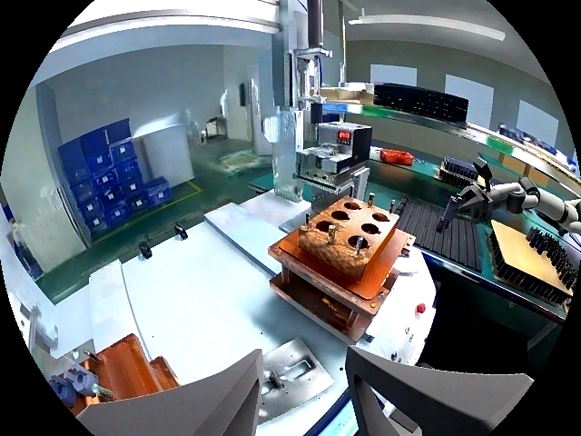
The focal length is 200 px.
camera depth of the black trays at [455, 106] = 17.3 inches
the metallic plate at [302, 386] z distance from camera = 9.3 inches
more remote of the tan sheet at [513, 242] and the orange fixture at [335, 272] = the tan sheet
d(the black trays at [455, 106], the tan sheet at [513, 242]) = 20.9 inches
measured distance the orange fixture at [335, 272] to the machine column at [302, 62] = 18.9 inches
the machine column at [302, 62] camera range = 15.7 inches
